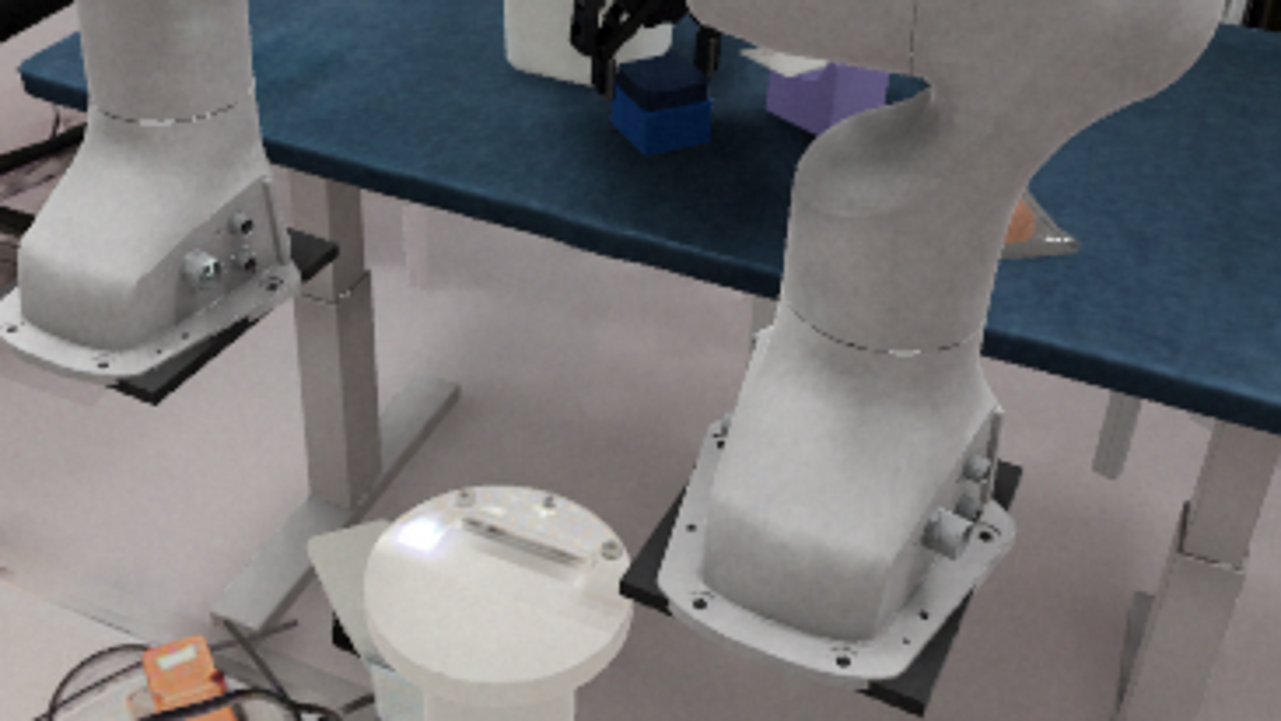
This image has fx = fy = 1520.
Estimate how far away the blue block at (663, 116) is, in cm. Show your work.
True size: about 8.1 cm
Opposite edges: (655, 56), (668, 150)
Apparent size = sqrt((668 - 655)^2 + (150 - 56)^2) = 95 px
Distance = focal length * true size / apparent size = 1520 * 8.1 / 95 = 129.6 cm
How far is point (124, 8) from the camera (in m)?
0.947
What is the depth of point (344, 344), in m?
1.763
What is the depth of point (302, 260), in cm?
109.6
